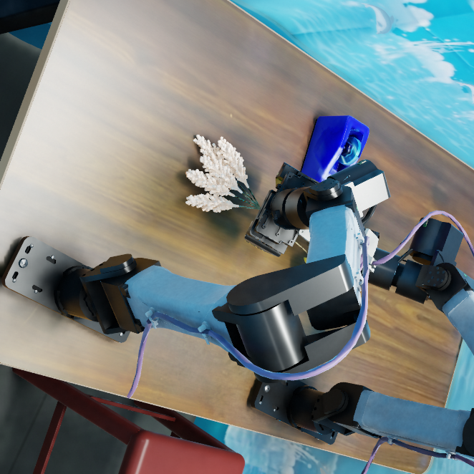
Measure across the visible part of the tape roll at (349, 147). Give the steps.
True size ≈ 4.5 cm
Edges: (344, 165), (357, 139)
Apparent size = √((357 - 344)² + (165 - 139)²) = 29 px
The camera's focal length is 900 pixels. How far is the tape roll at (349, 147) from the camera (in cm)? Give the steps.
Distance from the camera = focal length × true size / apparent size = 900 × 4.5 / 29 = 139.7 cm
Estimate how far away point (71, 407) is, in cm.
175.8
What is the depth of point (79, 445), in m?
2.038
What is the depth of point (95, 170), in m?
1.202
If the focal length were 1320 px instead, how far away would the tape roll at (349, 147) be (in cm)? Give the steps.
Distance from the camera = focal length × true size / apparent size = 1320 × 4.5 / 29 = 204.8 cm
